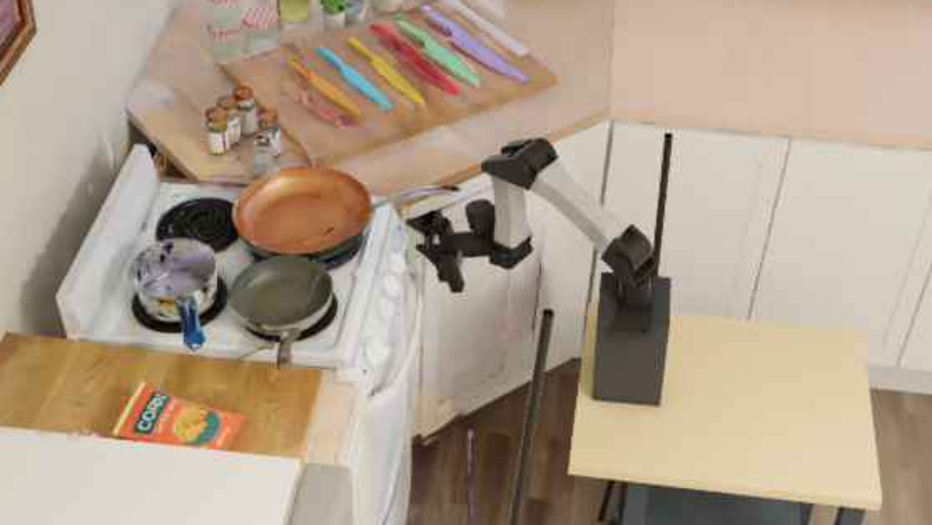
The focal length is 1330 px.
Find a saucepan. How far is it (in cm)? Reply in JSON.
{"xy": [177, 290], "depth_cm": 269.4}
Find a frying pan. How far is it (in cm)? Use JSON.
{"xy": [333, 223], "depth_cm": 285.6}
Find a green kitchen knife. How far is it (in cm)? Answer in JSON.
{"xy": [458, 69], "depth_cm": 330.8}
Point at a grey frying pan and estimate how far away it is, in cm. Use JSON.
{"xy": [269, 300], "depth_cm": 267.3}
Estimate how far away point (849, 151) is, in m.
3.297
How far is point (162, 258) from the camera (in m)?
2.704
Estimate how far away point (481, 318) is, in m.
3.427
